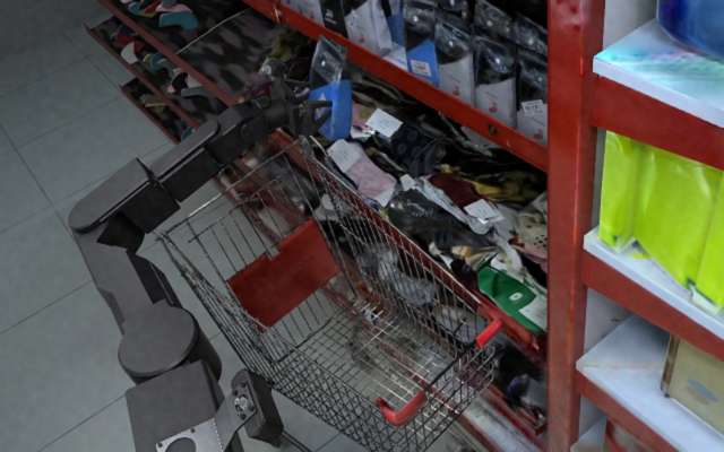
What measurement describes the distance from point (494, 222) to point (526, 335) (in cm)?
23.9

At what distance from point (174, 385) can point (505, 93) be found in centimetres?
71.3

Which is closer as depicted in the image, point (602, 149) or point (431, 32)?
point (602, 149)

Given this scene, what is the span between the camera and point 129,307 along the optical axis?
1.090 m

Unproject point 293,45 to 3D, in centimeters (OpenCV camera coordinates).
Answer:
(-19.8, -52.1, 204.6)

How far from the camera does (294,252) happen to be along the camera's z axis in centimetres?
170.8

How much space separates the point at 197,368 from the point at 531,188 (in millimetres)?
845

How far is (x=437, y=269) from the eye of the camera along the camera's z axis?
1.483 meters

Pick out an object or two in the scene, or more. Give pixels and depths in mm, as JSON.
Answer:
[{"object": "wire shopping cart", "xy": [273, 300], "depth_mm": 1691}, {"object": "red shelf", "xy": [397, 69], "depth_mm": 1427}, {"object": "dark grey socks", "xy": [444, 216], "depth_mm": 1489}]

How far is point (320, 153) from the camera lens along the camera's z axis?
5.739 ft

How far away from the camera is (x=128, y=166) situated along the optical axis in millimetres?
1279

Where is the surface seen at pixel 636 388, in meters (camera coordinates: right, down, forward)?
(0.466, 0.276, 1.202)

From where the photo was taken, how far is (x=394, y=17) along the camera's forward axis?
1.500 meters

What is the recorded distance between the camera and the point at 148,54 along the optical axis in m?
3.004

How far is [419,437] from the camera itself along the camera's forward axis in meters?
2.047

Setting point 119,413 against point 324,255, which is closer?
point 324,255

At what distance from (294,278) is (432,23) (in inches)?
28.26

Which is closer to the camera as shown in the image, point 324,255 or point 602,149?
point 602,149
